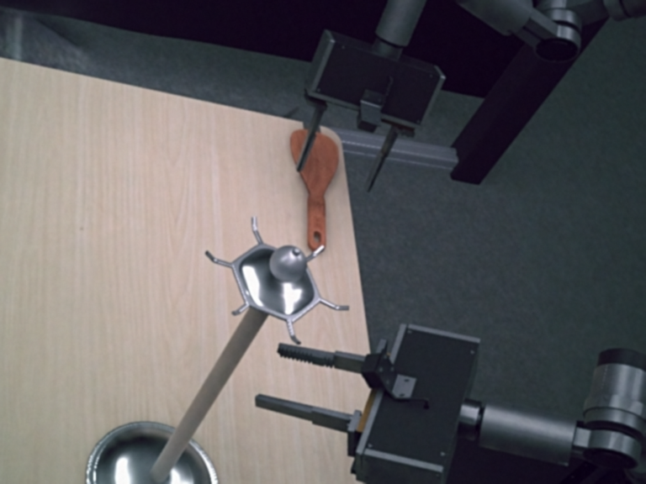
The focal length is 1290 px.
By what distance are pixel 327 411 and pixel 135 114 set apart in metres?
0.69

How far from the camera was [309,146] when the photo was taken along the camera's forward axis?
1673 mm

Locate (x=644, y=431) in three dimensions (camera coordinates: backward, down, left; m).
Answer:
(-1.134, 0.167, -0.284)

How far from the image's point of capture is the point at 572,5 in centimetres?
174.5

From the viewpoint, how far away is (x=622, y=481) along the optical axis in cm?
190.5

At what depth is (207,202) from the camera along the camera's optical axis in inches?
65.96

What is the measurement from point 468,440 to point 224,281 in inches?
27.93

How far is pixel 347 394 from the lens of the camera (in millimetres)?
1580

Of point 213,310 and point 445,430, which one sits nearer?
point 445,430

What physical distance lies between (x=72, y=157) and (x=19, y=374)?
33.2cm

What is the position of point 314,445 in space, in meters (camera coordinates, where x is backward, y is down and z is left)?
(-1.515, 0.240, 0.010)

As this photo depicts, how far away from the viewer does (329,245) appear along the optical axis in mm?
1716

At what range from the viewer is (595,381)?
3.794 ft

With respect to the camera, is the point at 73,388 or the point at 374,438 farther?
the point at 73,388

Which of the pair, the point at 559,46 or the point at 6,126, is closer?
the point at 6,126

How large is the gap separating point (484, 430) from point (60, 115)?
0.79 meters

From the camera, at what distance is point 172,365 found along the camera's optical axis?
1.50 meters
